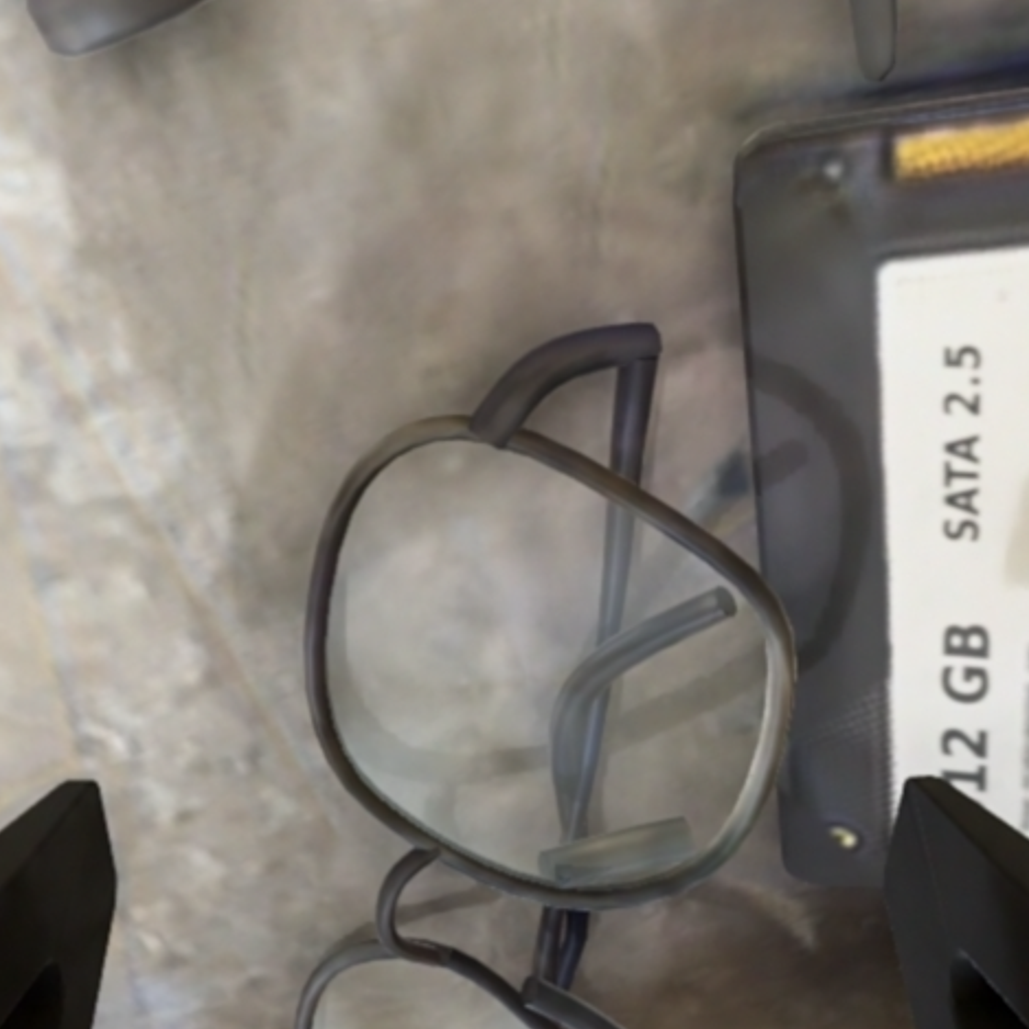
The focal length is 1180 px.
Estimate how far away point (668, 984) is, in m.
0.159
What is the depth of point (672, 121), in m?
0.107
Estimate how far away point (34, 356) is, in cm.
10.3
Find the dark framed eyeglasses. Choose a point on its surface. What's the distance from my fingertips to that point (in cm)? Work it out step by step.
Where the fingertips would meet: pixel (502, 829), depth: about 10.8 cm
Dark framed eyeglasses: pixel (575, 707), depth: about 11.9 cm
Ahead = object depth - fingertip depth = 11.9 - 10.8 = 1.1 cm
Right of the fingertips: about 0.8 cm
Down from the fingertips: about -0.9 cm
Distance = sqrt(ahead^2 + right^2 + down^2) = sqrt(1.1^2 + 0.8^2 + (-0.9)^2) = 1.6 cm
